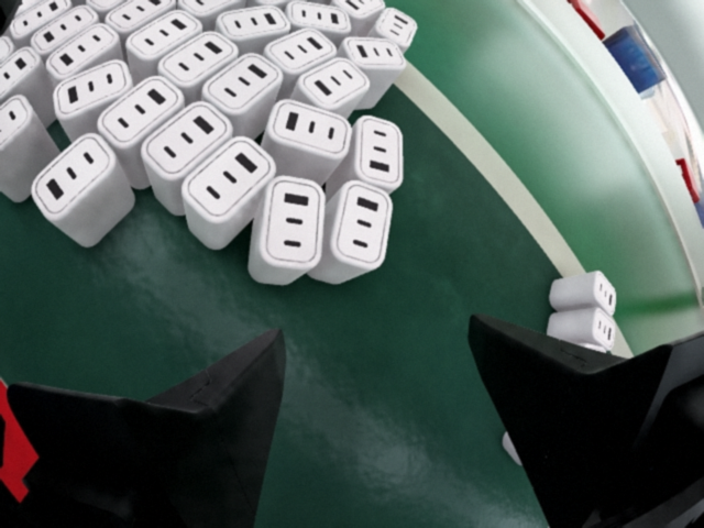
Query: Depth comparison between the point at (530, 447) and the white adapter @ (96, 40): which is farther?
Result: The white adapter @ (96, 40)
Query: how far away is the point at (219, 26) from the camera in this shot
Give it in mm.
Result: 161 millimetres
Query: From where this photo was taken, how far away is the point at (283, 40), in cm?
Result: 17.5 centimetres
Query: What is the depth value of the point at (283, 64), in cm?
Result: 17.2 centimetres
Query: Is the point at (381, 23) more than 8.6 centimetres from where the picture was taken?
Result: Yes
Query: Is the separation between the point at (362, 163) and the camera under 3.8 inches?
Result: No
